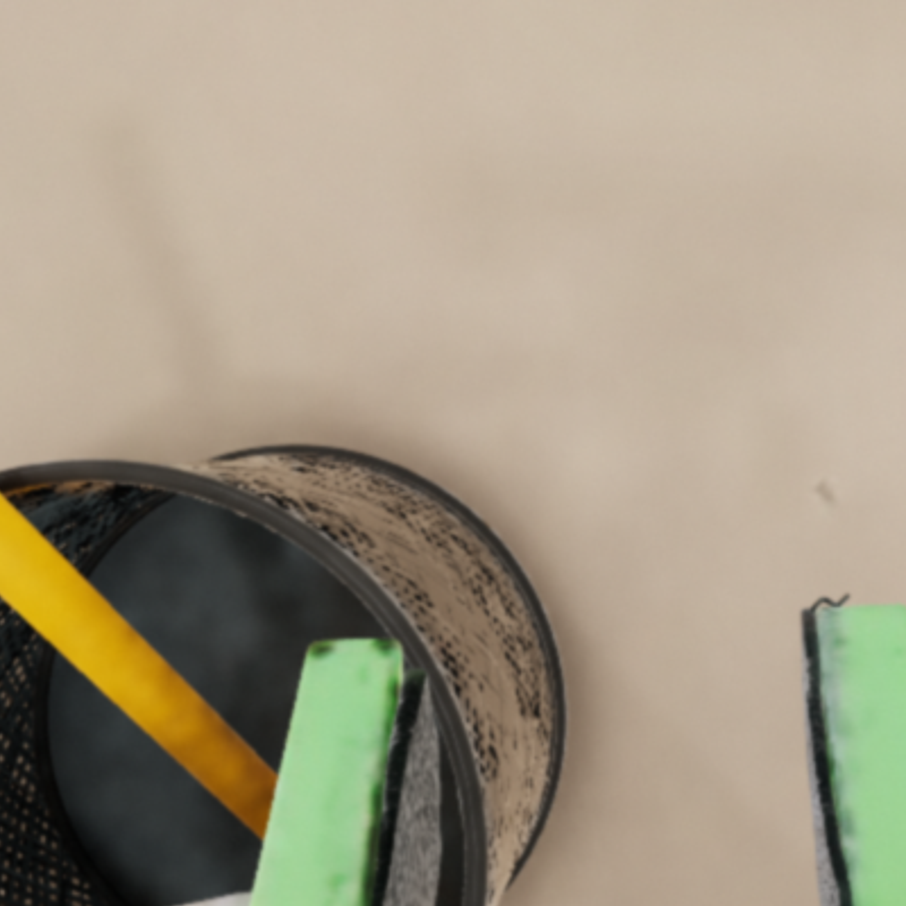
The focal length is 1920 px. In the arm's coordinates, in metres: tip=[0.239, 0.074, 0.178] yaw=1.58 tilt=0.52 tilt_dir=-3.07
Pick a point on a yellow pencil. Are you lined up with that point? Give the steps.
Yellow pencil: at (66, 610)
Where the gripper would land: (669, 583)
Error right in the picture: about -0.061 m
Error up in the picture: about 0.010 m
Picture right, in the arm's axes = (cos(yaw), sin(yaw)) = (cos(1.58), sin(1.58)) = (-0.009, 1.000)
Picture up, in the arm's axes = (-sin(yaw), cos(yaw)) = (-1.000, -0.009)
Move = error right * picture right + error up * picture up = -0.061 * (-0.009, 1.000) + 0.010 * (-1.000, -0.009) = (-0.009, -0.061) m
New position = tip + move = (0.239, 0.074) + (-0.009, -0.061) = (0.230, 0.013) m
Length of the move = sqrt((-0.009)^2 + (-0.061)^2) = 0.062 m
Lined up (within 0.02 m)? 0.062 >= 0.02, so no
